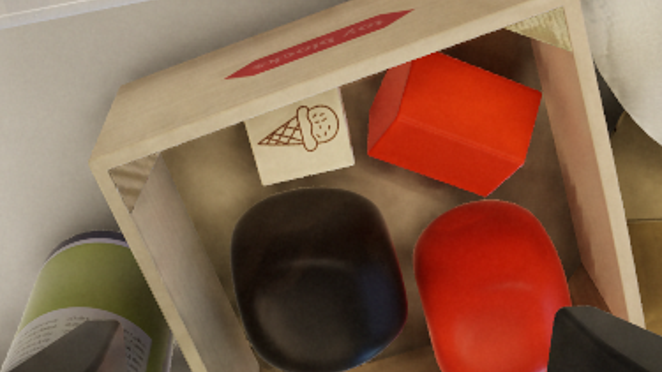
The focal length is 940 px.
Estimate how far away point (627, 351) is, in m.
0.093
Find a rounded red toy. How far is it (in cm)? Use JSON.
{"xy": [491, 325], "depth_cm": 28.4}
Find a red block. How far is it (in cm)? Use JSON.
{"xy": [459, 148], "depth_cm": 27.0}
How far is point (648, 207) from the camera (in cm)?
28.6
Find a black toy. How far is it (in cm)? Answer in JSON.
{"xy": [334, 263], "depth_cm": 27.3}
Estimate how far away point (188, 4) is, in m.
0.284
